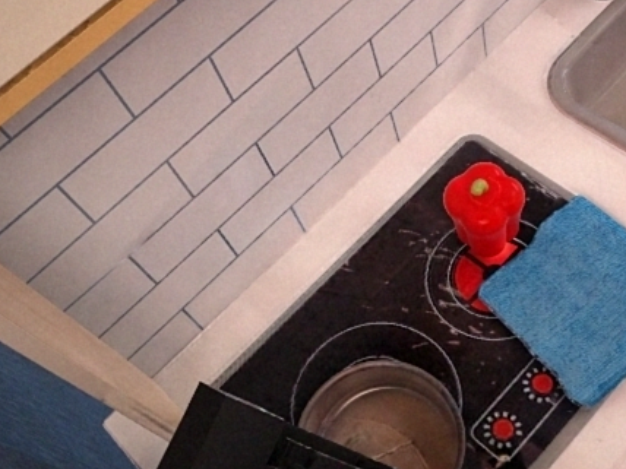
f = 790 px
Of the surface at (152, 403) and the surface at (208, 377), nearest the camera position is the surface at (152, 403).
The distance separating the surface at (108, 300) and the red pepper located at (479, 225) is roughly 221 millimetres.
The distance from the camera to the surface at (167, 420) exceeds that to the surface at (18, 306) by 86 millimetres.
